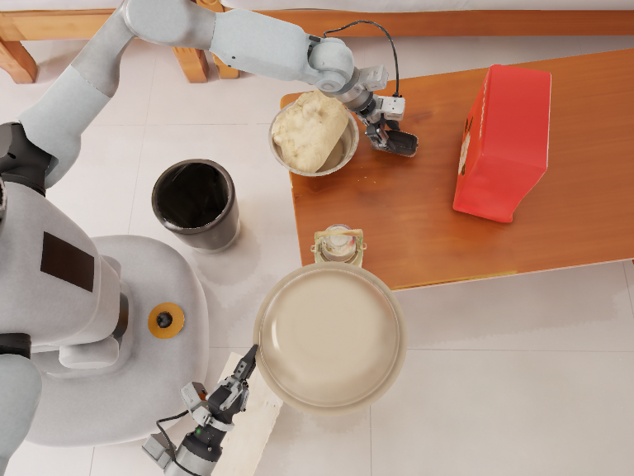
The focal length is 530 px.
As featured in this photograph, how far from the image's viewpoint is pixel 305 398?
86.3 cm

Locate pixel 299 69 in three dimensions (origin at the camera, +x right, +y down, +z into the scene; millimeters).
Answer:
(-35, -327, 1034)

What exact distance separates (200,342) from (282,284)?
22.72 inches

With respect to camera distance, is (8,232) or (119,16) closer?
(8,232)

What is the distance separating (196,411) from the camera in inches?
35.05

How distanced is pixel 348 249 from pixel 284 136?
14.79 inches

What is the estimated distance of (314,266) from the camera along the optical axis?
37.96 inches

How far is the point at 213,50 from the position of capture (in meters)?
1.002

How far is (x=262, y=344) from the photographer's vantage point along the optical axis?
35.51 inches

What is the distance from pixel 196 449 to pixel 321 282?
0.337 metres

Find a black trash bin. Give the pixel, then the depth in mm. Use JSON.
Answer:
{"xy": [213, 207], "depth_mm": 1769}

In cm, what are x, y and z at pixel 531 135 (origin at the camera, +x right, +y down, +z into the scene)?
(42.4, -20.3, 105.0)

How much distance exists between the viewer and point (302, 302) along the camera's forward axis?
2.828 ft

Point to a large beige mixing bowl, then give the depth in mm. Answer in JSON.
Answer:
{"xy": [328, 341], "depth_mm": 836}

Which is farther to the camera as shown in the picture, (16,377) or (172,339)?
(172,339)

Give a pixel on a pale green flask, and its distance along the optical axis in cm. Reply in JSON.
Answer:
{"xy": [358, 252], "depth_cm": 111.8}

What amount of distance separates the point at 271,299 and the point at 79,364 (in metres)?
0.520

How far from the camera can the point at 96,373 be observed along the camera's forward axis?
131.0 centimetres

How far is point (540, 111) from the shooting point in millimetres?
1068

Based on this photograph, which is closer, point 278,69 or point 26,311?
point 26,311
